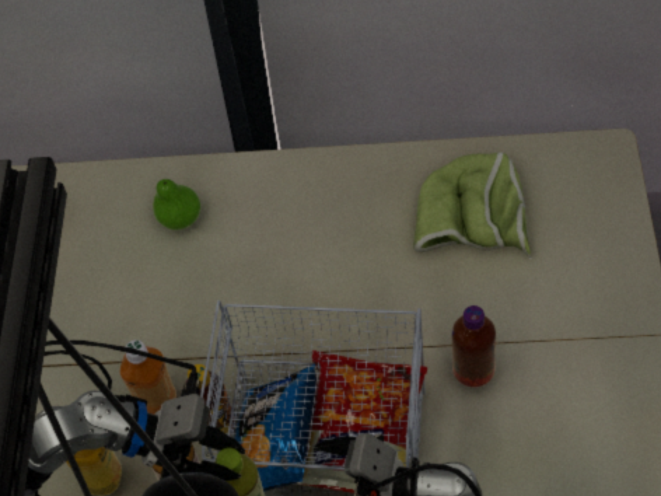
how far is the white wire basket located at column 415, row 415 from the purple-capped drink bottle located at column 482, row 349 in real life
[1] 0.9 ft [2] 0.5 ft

2

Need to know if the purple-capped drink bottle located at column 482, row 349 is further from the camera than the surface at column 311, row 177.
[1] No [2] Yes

1

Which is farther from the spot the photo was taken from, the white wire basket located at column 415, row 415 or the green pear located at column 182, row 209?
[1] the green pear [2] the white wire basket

1

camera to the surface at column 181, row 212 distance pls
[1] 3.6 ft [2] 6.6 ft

2

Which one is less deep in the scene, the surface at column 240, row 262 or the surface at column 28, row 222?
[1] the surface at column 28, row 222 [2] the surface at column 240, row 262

1

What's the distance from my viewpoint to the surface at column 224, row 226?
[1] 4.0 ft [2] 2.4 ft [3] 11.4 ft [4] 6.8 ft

4

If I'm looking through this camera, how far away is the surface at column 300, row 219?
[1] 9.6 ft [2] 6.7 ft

2

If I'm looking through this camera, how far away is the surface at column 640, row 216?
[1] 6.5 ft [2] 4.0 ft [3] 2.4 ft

1

